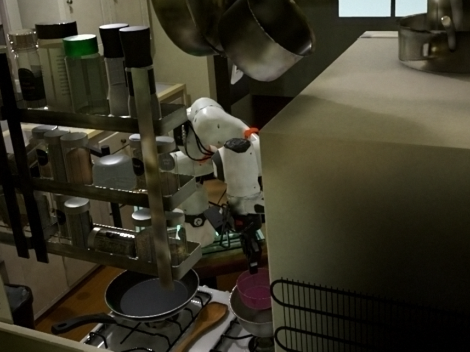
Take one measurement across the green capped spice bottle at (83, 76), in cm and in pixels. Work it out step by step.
Real size: about 5.3 cm
Edge pixels: (68, 79), (103, 73)
Apparent size = sqrt((103 - 68)^2 + (79 - 73)^2) = 36 px
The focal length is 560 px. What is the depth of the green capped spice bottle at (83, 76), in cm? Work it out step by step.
Distance from the camera = focal length * real size / apparent size = 560 * 5.3 / 36 = 82.4 cm
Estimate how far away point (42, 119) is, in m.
0.922
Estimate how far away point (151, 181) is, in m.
0.868
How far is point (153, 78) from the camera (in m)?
0.851
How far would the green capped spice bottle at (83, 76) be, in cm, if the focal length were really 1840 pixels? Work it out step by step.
Distance from the camera = focal length * real size / apparent size = 1840 * 5.3 / 36 = 270.9 cm
